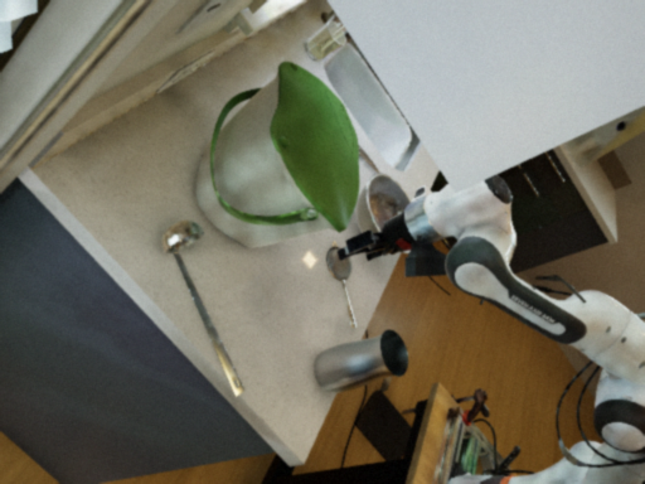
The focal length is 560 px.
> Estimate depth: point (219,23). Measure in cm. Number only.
93.1
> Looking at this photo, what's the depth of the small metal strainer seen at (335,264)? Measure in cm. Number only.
116.7
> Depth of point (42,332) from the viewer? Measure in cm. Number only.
106.0
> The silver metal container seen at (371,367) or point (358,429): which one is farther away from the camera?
point (358,429)
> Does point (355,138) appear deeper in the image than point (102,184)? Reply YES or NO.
YES
